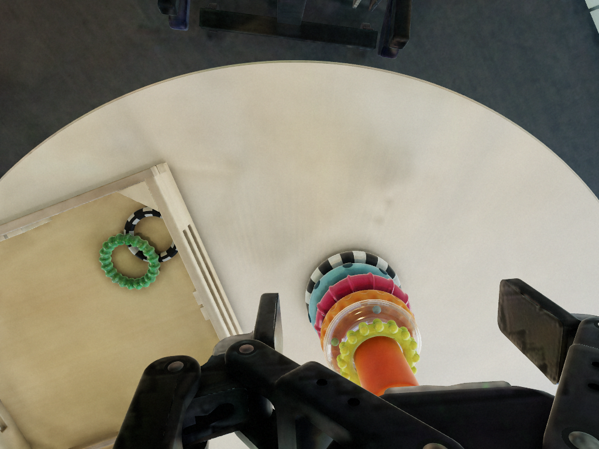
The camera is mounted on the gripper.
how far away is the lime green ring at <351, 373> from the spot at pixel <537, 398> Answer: 25.1cm
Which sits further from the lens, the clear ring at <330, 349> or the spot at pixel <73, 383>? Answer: The spot at pixel <73, 383>
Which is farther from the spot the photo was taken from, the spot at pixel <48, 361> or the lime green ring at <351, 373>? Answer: The spot at pixel <48, 361>
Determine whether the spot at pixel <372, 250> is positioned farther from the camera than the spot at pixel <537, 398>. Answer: Yes
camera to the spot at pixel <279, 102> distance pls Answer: 40.1cm
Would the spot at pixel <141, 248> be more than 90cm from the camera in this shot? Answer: No
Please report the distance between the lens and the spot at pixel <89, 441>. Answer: 48.3cm
